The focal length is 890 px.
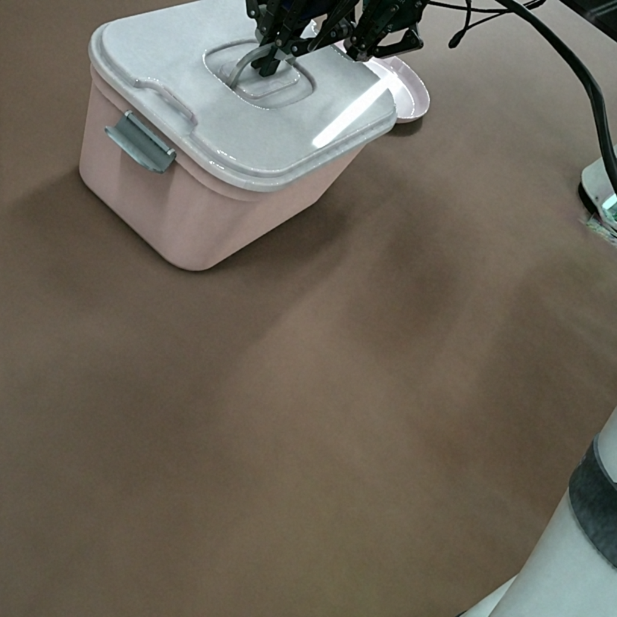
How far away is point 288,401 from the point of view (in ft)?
2.875

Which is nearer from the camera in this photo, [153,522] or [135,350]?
[153,522]

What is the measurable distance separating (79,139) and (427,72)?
0.690 meters

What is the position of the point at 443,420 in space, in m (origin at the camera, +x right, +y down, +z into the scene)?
(0.146, 0.120, 0.957)

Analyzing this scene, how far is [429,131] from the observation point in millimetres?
1343

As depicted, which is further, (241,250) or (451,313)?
(451,313)

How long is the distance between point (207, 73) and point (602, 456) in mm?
619

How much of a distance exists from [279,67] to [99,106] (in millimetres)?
202

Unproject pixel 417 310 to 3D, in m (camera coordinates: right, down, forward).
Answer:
(0.129, 0.002, 1.057)

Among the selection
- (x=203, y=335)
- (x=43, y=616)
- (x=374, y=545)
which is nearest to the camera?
(x=43, y=616)

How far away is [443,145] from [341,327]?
1.559 feet

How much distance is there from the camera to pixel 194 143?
0.802 metres

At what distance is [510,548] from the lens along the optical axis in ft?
2.893

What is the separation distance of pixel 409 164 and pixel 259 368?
49.2cm

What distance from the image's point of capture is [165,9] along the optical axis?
91.1cm

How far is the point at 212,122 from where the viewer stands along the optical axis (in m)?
0.819

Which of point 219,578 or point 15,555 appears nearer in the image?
point 15,555

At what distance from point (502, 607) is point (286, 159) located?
54.3cm

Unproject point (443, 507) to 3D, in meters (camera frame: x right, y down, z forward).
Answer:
(0.133, 0.196, 0.878)

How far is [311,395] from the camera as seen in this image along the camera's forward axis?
89.5cm

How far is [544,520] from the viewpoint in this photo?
928 millimetres

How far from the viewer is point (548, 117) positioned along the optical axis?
1.561 metres

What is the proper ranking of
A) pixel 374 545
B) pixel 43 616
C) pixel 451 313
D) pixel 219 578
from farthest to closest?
pixel 451 313
pixel 374 545
pixel 219 578
pixel 43 616
